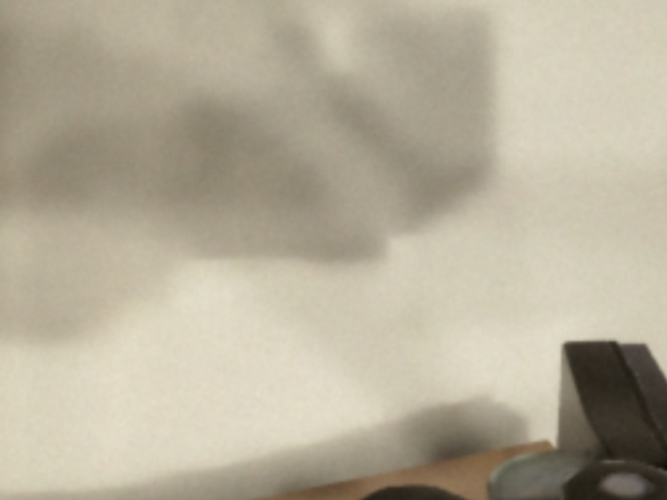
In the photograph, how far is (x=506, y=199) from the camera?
9.36 inches

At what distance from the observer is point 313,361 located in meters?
0.232

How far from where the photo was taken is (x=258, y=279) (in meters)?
0.226

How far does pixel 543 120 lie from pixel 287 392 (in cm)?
6.7

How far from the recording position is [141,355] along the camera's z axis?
22.5 cm

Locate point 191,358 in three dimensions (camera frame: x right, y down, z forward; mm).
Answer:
(-24, 19, 226)

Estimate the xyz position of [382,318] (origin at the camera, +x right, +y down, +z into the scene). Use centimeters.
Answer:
(0.9, 1.2, 23.5)

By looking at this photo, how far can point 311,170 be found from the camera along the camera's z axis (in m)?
0.225

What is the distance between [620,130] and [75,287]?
10.2 cm

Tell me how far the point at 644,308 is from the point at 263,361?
7.6 cm

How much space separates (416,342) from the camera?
238mm

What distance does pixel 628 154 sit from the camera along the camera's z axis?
244mm

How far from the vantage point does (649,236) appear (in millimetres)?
249

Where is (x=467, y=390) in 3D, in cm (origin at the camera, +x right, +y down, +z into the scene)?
(2.5, 2.6, 24.4)

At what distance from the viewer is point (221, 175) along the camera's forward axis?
8.73 inches
